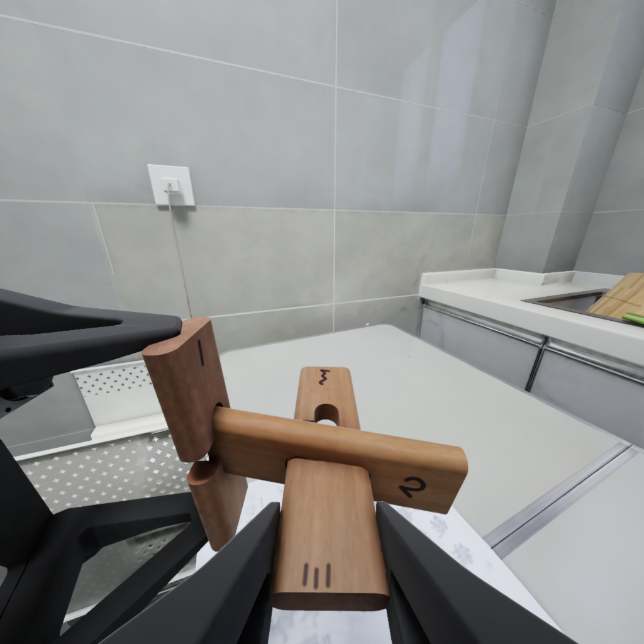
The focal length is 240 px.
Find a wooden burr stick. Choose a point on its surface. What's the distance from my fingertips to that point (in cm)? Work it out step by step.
Where the fingertips would meet: pixel (328, 522), depth: about 7.0 cm
Wooden burr stick: pixel (322, 511), depth: about 6.9 cm
Ahead = object depth - fingertip depth = 6.9 - 7.0 = -0.1 cm
Right of the fingertips: about -0.2 cm
Down from the fingertips: about -0.4 cm
Distance = sqrt(ahead^2 + right^2 + down^2) = sqrt((-0.1)^2 + (-0.2)^2 + (-0.4)^2) = 0.5 cm
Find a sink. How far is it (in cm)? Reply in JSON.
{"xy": [571, 300], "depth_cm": 73.7}
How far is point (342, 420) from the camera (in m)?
0.10
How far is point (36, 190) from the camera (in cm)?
51.0
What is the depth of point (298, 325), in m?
0.82
